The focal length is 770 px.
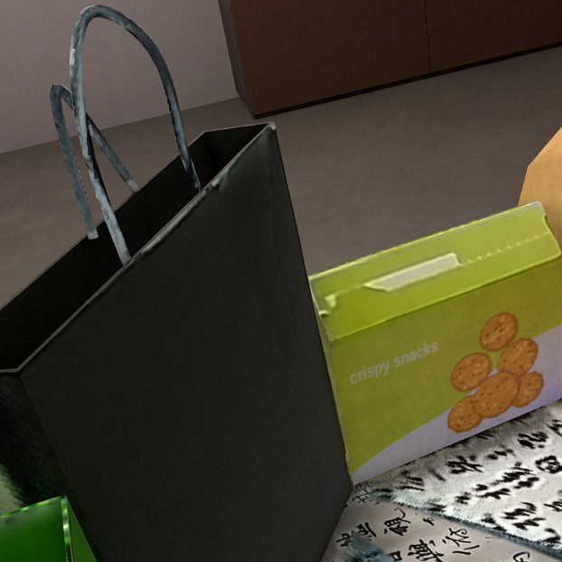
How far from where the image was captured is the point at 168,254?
0.40 meters

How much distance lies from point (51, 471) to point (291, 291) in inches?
9.06

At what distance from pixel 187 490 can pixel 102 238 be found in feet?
0.48

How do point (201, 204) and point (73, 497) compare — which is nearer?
point (73, 497)

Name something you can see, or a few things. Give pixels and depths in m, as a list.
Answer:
- black paper bag (222, 468): 0.459 m
- green snack box (394, 341): 0.605 m

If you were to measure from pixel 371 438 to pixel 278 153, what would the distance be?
0.27 metres

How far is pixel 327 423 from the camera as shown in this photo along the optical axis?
600 millimetres

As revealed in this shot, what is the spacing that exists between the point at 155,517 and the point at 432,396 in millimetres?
313

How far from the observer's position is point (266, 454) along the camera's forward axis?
20.00 inches

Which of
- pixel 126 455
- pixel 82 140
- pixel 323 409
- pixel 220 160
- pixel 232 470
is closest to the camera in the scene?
pixel 82 140

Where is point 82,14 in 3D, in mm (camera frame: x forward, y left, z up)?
(329, 84, 113)

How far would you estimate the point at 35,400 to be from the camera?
0.32 metres

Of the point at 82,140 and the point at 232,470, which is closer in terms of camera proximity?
the point at 82,140

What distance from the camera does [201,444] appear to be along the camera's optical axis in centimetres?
43.7

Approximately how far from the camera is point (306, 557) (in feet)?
1.90

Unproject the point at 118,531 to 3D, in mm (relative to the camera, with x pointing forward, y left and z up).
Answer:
(374, 79, -122)

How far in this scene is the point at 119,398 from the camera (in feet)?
1.21

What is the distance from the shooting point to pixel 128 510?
0.38 meters
